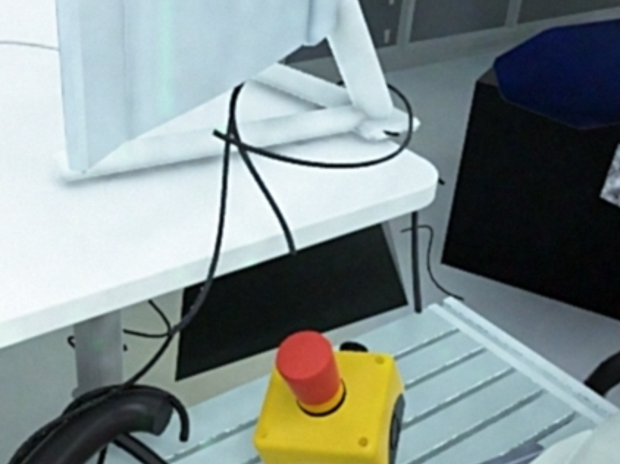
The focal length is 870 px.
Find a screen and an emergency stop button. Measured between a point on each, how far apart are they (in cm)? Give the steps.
Screen: at (237, 13), depth ≈ 51.8 cm
Emergency stop button: at (334, 439), depth ≈ 50.7 cm
Offset across the image ≈ 25.9 cm
Depth offset = 51.8 - 50.7 = 1.1 cm
Distance = sqrt(offset across the image^2 + depth offset^2) = sqrt(25.9^2 + 1.1^2) = 25.9 cm
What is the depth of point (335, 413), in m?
0.517
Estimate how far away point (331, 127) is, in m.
0.737
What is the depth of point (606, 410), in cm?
62.9
